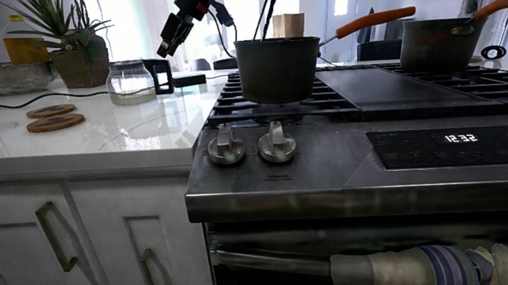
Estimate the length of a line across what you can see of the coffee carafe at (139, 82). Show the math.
Physical span ~ 10.6 cm
Edge pixels: (136, 60), (142, 102)
Apparent span = sqrt((142 - 136)**2 + (102 - 60)**2) = 42 px
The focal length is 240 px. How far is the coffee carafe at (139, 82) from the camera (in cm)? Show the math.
Distance from the camera = focal length * physical span / apparent span = 240 * 10.6 / 42 = 60.6 cm
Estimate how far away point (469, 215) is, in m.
0.391
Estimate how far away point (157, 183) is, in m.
0.414
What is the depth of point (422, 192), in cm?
29.4
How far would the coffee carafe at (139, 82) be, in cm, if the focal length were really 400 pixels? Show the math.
Distance from the camera = focal length * physical span / apparent span = 400 * 10.6 / 42 = 101.0 cm
